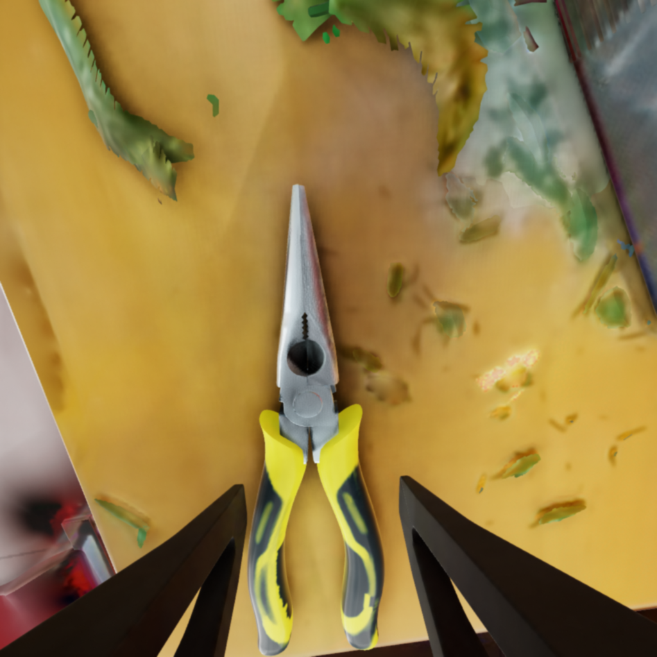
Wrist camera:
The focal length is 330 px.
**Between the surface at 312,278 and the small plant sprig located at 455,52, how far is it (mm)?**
56

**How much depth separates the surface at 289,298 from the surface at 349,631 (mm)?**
32

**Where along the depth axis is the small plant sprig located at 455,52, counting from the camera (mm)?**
65

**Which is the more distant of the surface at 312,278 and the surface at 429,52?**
surface at 312,278

